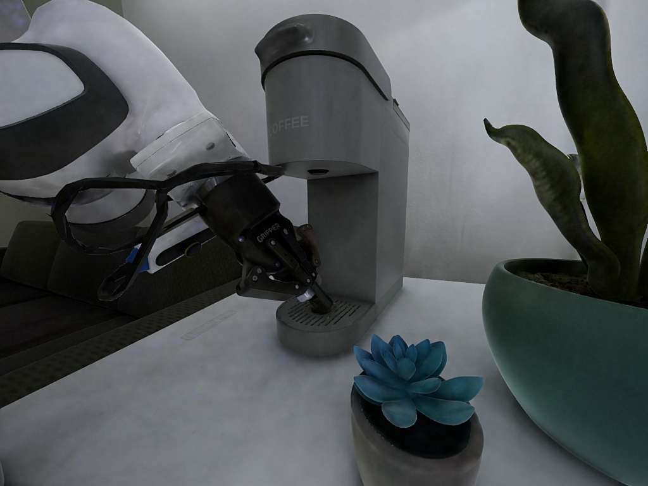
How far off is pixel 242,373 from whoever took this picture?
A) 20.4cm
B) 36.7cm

A

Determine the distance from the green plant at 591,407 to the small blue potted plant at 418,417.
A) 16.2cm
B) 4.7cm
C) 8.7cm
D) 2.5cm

C

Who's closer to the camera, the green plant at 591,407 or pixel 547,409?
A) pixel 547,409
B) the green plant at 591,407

B

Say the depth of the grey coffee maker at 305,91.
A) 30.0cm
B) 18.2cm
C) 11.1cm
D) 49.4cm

B

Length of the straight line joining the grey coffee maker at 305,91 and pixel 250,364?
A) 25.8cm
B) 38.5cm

A

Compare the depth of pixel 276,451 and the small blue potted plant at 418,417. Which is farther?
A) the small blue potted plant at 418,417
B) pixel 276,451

B

